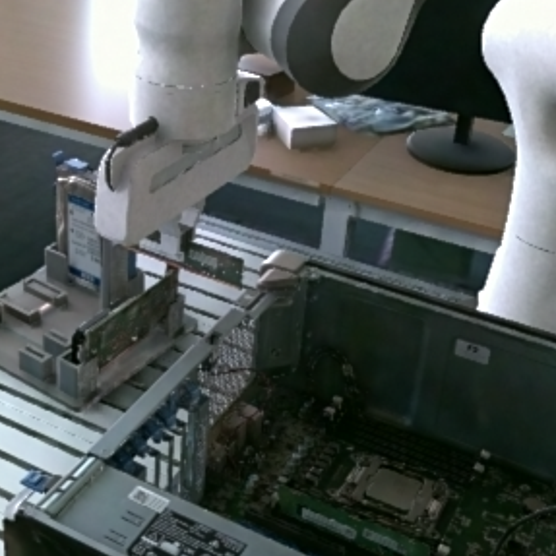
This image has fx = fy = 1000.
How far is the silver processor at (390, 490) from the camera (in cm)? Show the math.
Actual span ≈ 4.7 cm
Opposite edges: (368, 481), (420, 502)
Span in pixels = sqrt((420 - 368)^2 + (502 - 481)^2) = 56 px
Depth = focal length * actual span / span in pixels = 1000 * 4.7 / 56 = 83.9 cm
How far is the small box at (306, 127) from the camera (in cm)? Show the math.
Actual span ≈ 12.6 cm
Opposite edges: (271, 127), (337, 127)
Span in pixels = 337 - 271 = 66 px
Depth = focal length * actual span / span in pixels = 1000 * 12.6 / 66 = 190.9 cm
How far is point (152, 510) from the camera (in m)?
0.67
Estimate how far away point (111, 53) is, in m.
2.26
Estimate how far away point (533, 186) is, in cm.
102.5
